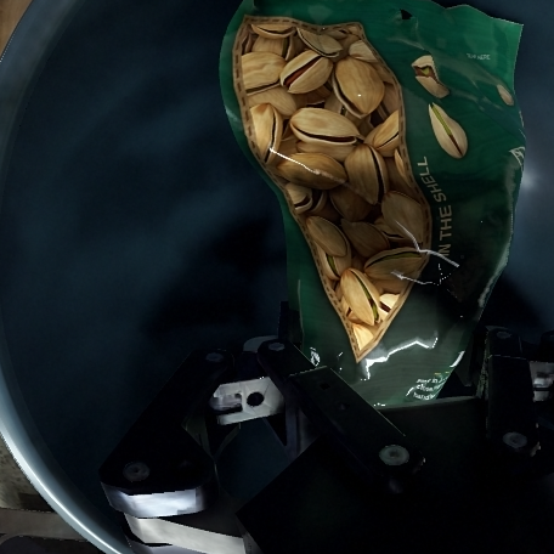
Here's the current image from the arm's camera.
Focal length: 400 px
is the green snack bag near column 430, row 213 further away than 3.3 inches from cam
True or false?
true
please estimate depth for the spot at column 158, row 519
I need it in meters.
0.068 meters
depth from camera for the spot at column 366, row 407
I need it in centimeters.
8.3 centimeters
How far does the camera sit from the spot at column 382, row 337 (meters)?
0.133 meters
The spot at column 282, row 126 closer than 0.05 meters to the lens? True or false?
false
